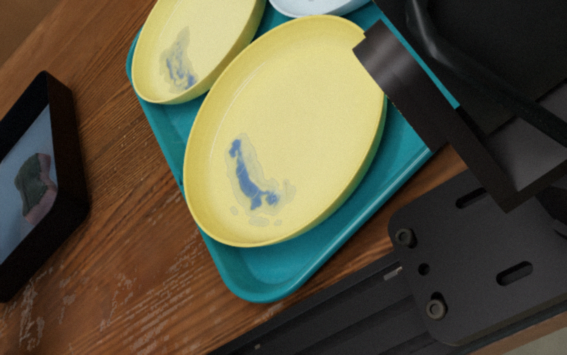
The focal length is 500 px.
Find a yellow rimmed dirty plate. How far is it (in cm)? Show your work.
Pixel: (278, 133)
Edges: (215, 240), (358, 26)
Size in the image = sqrt((358 - 215)**2 + (240 - 26)**2) = 257 px
Physical size ~ 18.4 cm
Depth = focal length * physical size / size in the image = 500 * 18.4 / 257 = 35.8 cm
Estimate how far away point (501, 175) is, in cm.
15.0
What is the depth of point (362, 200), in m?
0.32
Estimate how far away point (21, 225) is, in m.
0.61
